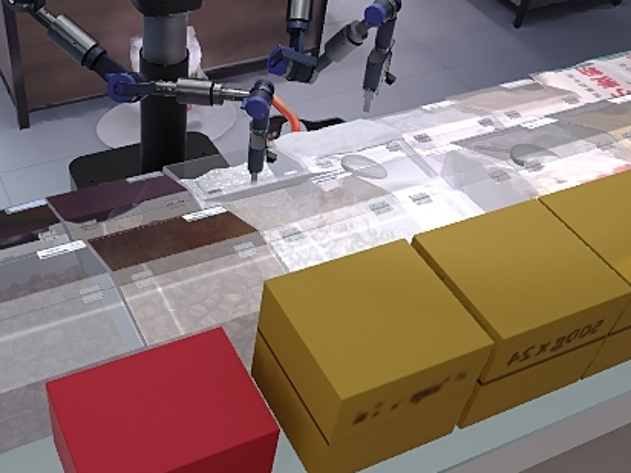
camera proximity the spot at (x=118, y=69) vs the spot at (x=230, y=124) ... The spot at (x=118, y=69)
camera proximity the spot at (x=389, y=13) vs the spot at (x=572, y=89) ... The spot at (x=389, y=13)
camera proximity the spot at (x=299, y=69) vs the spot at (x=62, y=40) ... The spot at (x=62, y=40)
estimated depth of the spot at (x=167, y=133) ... 2.65 m
